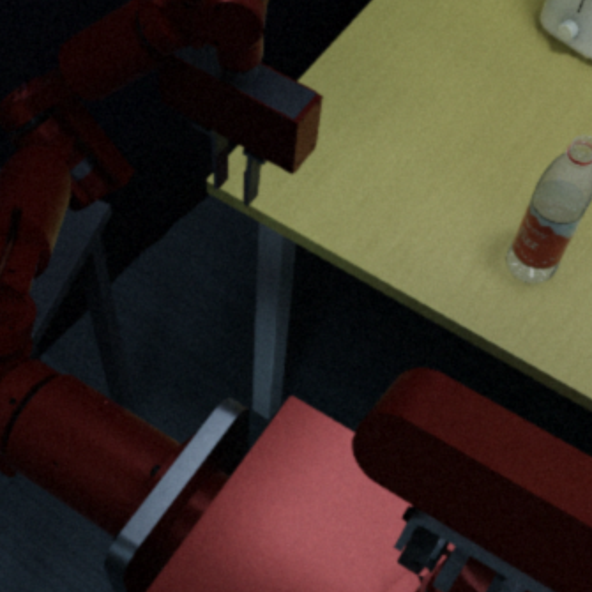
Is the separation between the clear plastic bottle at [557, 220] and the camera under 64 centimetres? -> no
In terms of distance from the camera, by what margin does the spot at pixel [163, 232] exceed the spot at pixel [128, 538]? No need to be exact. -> 158 centimetres
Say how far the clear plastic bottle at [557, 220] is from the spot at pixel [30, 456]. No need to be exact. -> 70 centimetres
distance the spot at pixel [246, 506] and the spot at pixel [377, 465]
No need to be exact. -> 18 centimetres
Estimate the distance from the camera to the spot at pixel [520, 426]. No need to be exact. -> 44 centimetres
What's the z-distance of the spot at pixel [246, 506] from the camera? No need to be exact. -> 60 centimetres
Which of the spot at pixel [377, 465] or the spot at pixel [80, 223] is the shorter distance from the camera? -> the spot at pixel [377, 465]
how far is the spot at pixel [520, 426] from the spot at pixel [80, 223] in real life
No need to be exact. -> 99 centimetres
